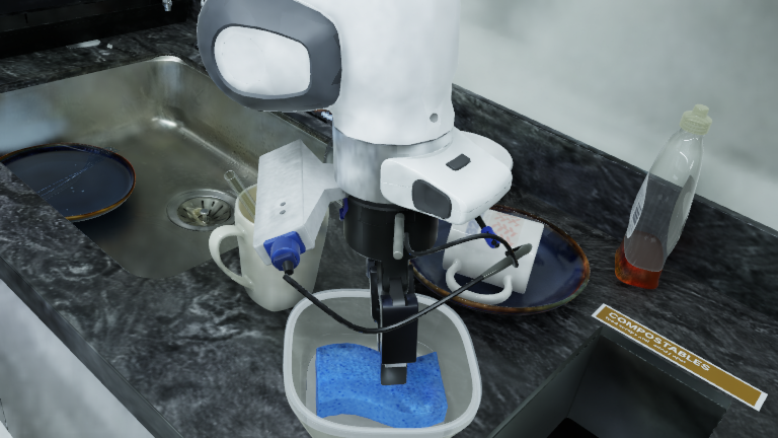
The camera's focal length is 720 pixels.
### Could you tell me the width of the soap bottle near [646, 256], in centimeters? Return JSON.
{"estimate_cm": 6.2}

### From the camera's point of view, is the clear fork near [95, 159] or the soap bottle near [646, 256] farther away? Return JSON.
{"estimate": "clear fork"}

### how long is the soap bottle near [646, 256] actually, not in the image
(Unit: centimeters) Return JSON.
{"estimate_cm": 19.4}

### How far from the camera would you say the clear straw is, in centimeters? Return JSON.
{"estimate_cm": 63.4}

